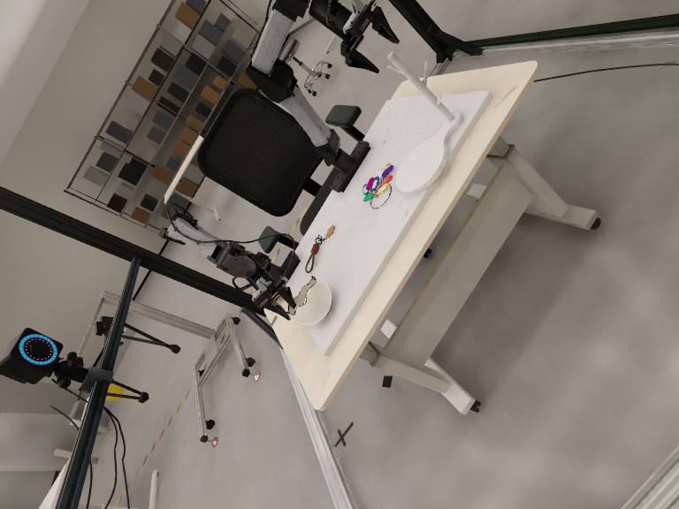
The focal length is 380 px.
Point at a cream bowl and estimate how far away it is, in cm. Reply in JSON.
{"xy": [315, 307], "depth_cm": 99.6}
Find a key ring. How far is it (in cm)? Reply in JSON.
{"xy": [371, 183], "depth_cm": 117.9}
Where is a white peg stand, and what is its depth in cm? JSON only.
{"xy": [426, 160], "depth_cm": 99.2}
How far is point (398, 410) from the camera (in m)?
1.528
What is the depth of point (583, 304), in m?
1.165
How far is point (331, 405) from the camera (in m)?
1.851
